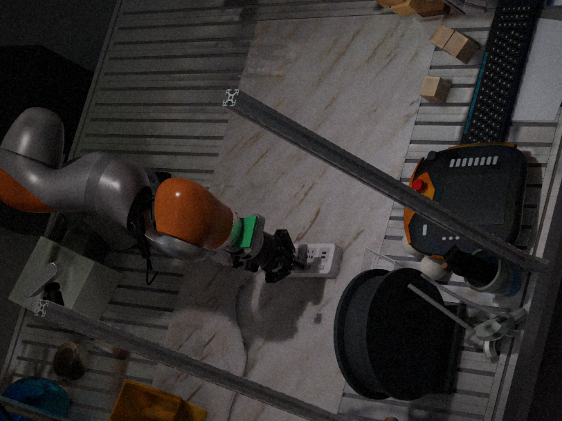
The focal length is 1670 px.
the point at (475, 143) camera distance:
11.5 feet.
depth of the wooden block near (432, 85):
12.1 feet.
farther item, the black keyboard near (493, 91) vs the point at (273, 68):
The point at (273, 68).
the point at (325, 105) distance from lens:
13.0 feet.
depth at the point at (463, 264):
10.8 feet.
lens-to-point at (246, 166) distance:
13.3 feet.
